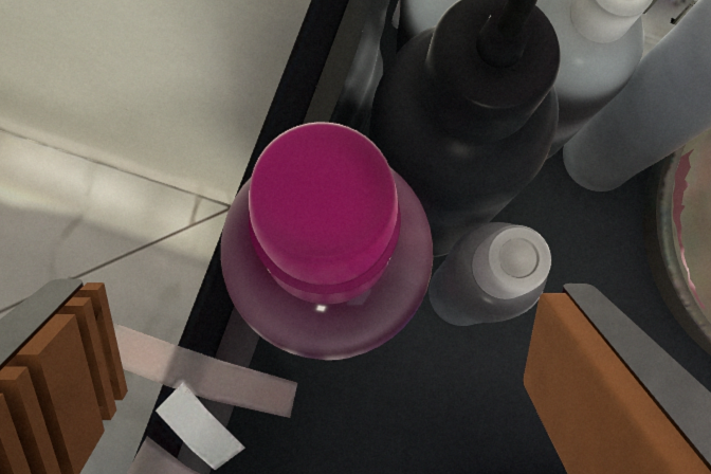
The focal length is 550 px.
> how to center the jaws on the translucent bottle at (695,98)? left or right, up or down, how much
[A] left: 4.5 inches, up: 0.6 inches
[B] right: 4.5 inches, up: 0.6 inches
[B]
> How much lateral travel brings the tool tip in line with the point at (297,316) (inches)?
Left: 0.3 inches.
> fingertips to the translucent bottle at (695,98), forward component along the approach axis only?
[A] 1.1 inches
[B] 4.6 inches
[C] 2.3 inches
[B]
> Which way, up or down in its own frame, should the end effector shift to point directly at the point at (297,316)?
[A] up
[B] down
[B]
